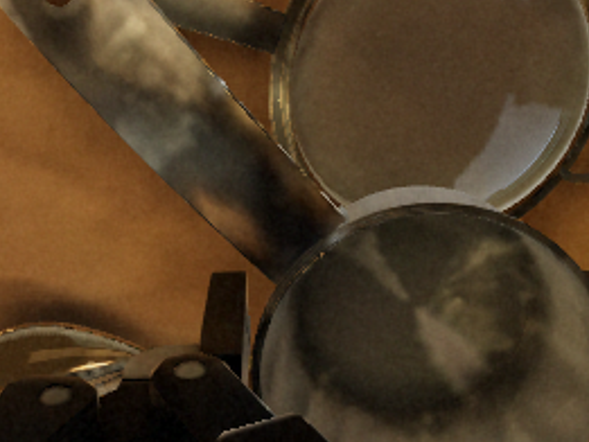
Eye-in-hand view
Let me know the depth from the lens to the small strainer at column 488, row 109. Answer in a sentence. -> The small strainer at column 488, row 109 has a depth from the camera of 15.5 centimeters.
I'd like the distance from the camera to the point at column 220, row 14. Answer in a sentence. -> From the lens, the point at column 220, row 14 is about 16.1 centimeters away.
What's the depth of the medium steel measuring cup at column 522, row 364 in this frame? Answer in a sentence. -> In camera coordinates, the medium steel measuring cup at column 522, row 364 has a depth of 17.3 centimeters.
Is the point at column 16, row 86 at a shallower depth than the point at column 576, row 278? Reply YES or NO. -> NO
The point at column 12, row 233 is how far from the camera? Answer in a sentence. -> The distance from the camera to the point at column 12, row 233 is 18.1 centimeters.
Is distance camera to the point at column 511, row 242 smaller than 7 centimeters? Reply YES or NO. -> NO
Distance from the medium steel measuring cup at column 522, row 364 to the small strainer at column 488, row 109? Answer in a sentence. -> The actual distance between the small strainer at column 488, row 109 and the medium steel measuring cup at column 522, row 364 is close to 5.5 centimeters.
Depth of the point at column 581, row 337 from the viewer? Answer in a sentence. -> From the look of it, the point at column 581, row 337 is 14.9 centimeters from the camera.
